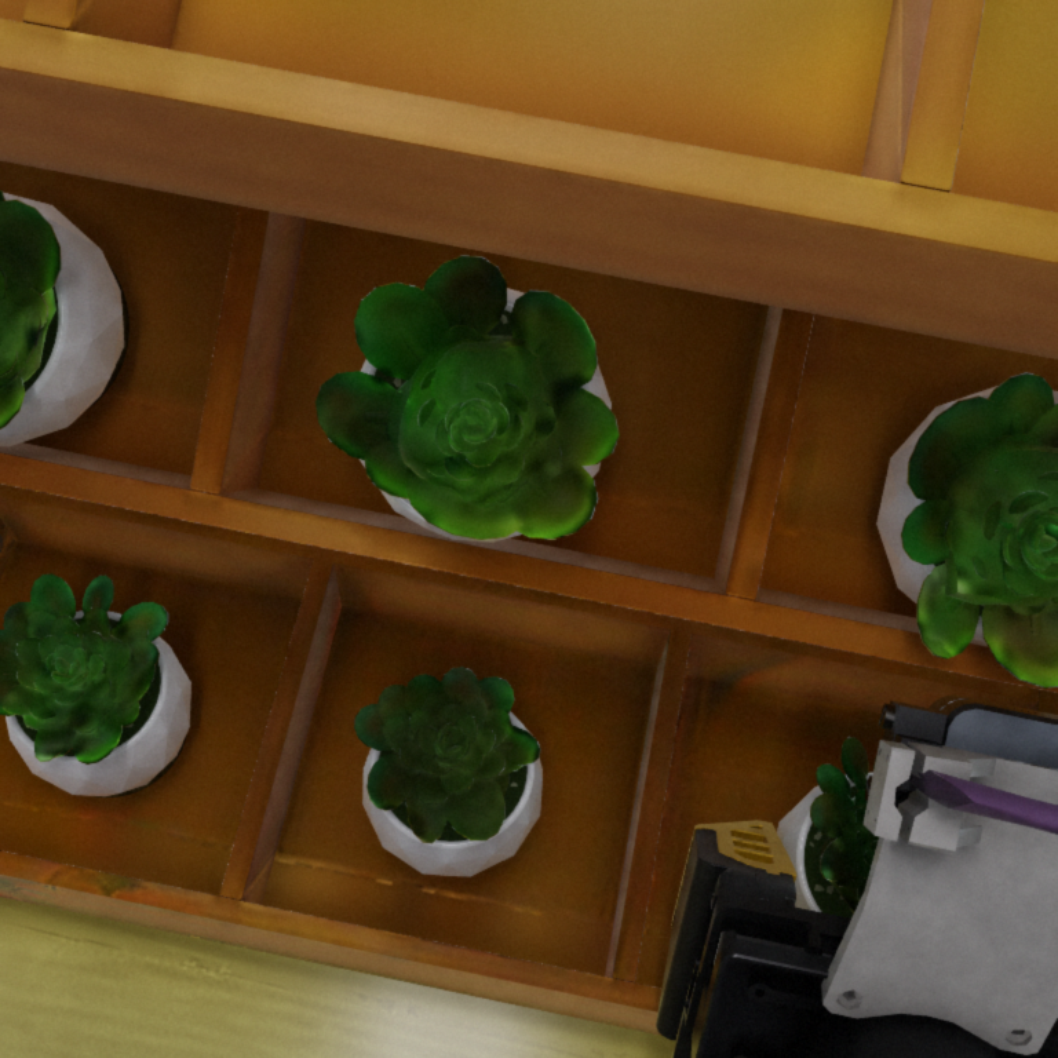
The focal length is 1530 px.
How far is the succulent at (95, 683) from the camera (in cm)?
50.5
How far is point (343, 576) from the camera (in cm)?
53.7
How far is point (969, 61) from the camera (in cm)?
21.3
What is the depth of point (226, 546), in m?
0.532
